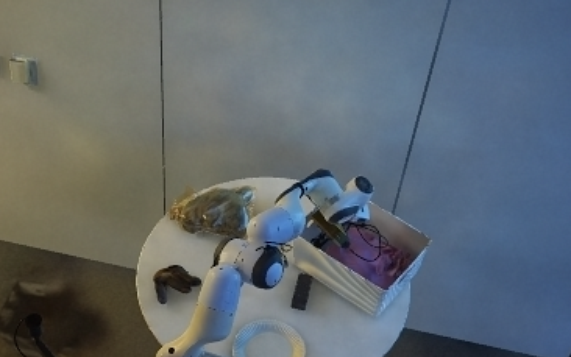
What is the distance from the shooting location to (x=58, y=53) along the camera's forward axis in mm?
3248

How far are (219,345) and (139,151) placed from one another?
47.76 inches

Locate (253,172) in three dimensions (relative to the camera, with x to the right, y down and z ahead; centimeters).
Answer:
(-13.4, -2.6, 348.6)

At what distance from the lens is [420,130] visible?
123.83 inches

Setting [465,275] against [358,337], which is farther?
[465,275]

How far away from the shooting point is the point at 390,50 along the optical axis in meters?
2.92

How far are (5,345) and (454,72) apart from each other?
2328 mm

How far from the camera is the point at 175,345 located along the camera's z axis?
7.548ft

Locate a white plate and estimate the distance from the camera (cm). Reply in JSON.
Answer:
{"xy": [264, 351], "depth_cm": 258.2}

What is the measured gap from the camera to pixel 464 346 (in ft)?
13.04

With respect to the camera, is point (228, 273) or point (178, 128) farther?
point (178, 128)

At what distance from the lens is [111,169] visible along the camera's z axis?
3650 millimetres

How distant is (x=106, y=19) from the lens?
3.08m

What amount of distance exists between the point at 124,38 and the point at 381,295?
1378 mm

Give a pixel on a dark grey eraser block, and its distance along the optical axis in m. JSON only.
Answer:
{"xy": [298, 296], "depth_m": 2.710}

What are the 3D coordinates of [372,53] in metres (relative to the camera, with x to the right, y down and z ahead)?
(0.310, -0.447, 2.947)

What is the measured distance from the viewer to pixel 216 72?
315.3 centimetres

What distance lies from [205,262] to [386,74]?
938mm
